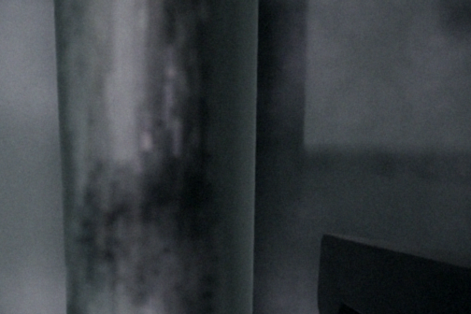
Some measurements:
[request] Distance, please: fingertips to pixel column 249, row 82. Answer in inches. Return JSON.
[reply] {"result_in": 1.6}
[request] how far up or down should you move the gripper, in its own frame, to line up on pixel column 281, row 138, in inches? Return JSON. Use signs: + is up.
[reply] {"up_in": 0.6}
[request] With depth held fixed, what translation aligns the gripper with pixel column 3, row 64, in inches? Return JSON. Use signs: + is right and up.
[reply] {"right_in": -1.5, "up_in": 1.2}
[request] Distance the end effector must still advance to come level with pixel column 281, row 138, in inches? Return JSON.
[reply] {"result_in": 1.4}
[request] Which direction and how far sideways to align the fingertips with pixel column 281, row 138, in inches? Return JSON. Positive means right.
[reply] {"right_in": 1.2}
[request] I want to know how far pixel column 3, row 64 is from the camera. Answer in inches. Return JSON.
[reply] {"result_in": 5.4}
